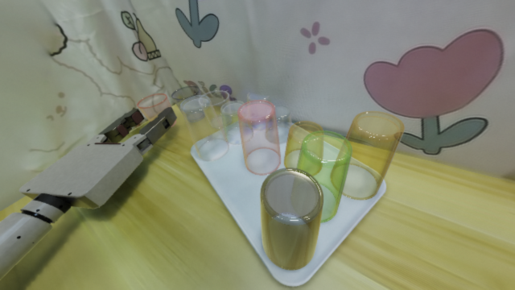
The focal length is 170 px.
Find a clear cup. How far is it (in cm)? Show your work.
Pixel: (214, 141)
Edge pixels: (192, 96), (217, 159)
Apparent size = √((217 − 192)² + (159 − 96)²) = 68 px
Actual size ≈ 14.9 cm
Distance from the camera = focal length × actual size / apparent size = 170 × 14.9 / 68 = 37.2 cm
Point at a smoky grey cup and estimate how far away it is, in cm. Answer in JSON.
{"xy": [291, 215], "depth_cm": 15.8}
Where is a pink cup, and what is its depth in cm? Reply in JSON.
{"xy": [260, 131], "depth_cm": 28.9}
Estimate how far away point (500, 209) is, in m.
0.271
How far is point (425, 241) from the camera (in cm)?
25.1
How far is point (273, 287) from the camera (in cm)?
23.2
